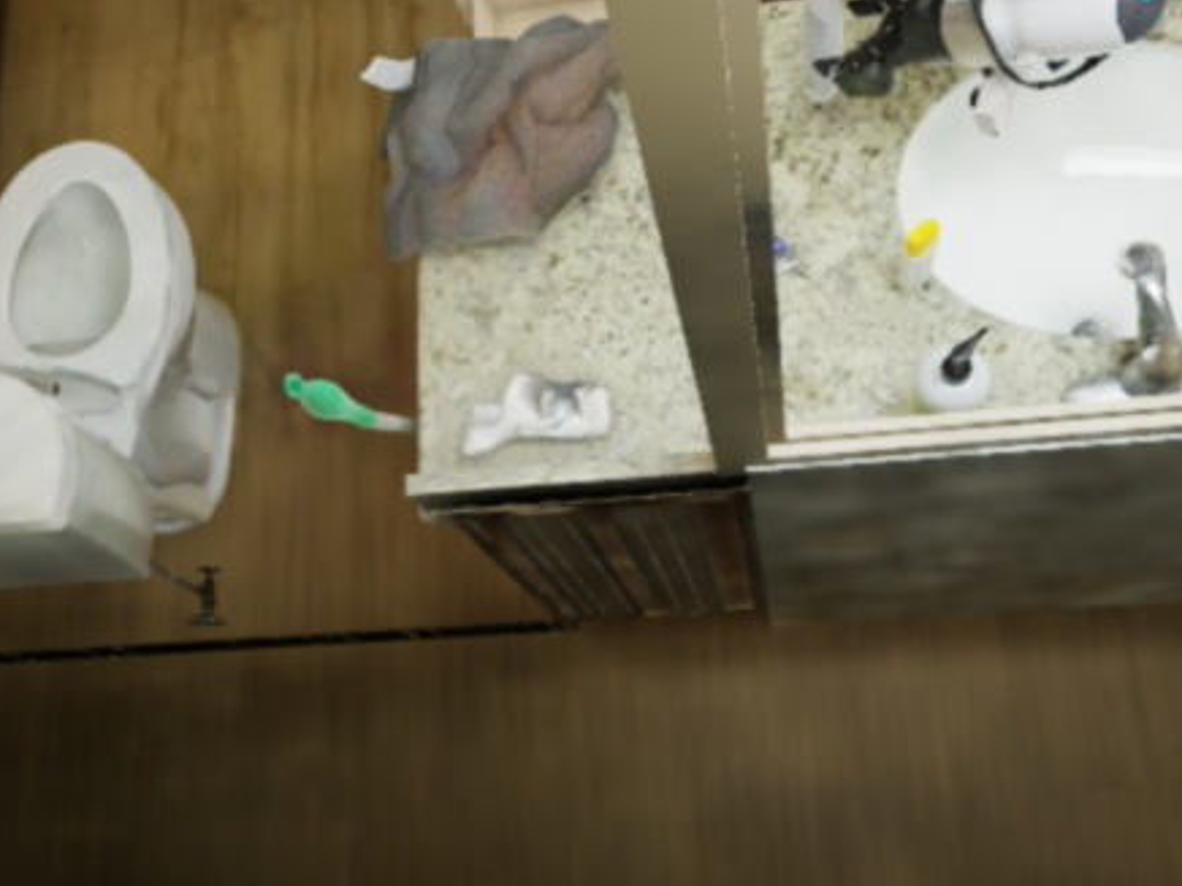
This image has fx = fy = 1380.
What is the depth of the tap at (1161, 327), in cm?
131.0
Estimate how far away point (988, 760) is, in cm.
204.5
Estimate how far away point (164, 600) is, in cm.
240.0
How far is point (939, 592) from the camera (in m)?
1.929
